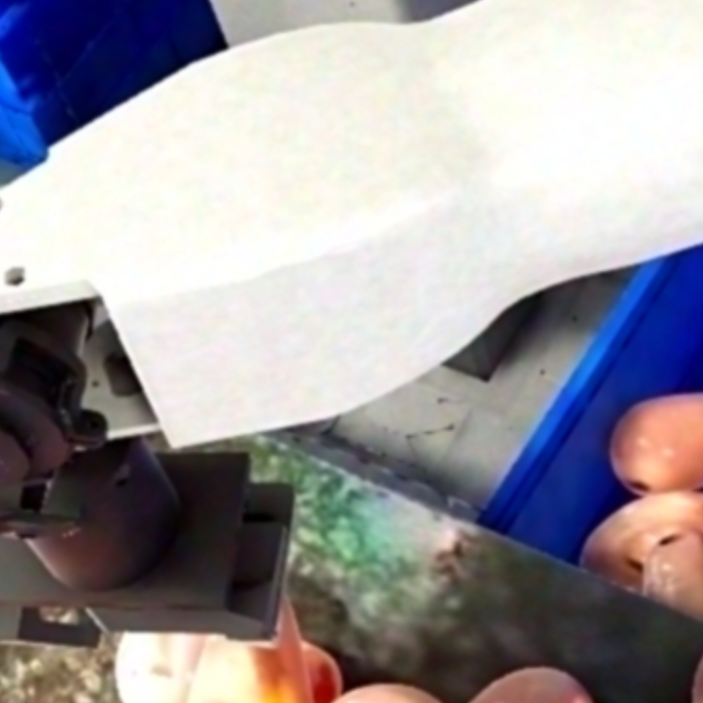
distance from camera to the crate at [11, 54]	1766 millimetres
depth reading for the surface at [590, 405]	1114 millimetres
foreground pick, the surface at [109, 206] vs the surface at [334, 500]	the surface at [109, 206]
the surface at [85, 112] depth beyond the surface at [194, 498]	1353 millimetres
viewer distance to the surface at [584, 500]	1174 millimetres
depth of the surface at [181, 245]	474 millimetres
